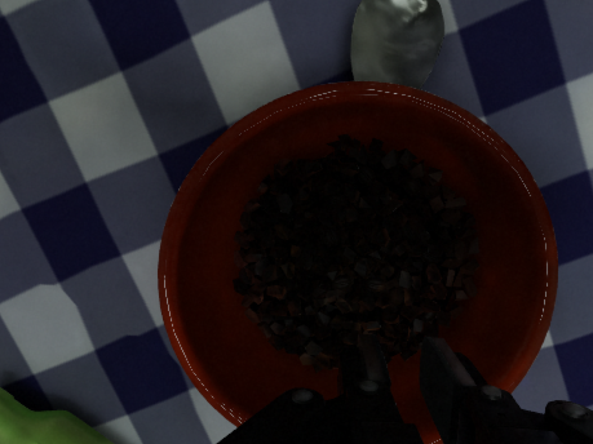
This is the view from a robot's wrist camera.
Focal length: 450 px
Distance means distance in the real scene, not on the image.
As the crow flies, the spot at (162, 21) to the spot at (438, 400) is 20.8 cm.
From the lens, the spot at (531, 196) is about 17.1 cm away.
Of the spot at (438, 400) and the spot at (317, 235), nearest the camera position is the spot at (438, 400).
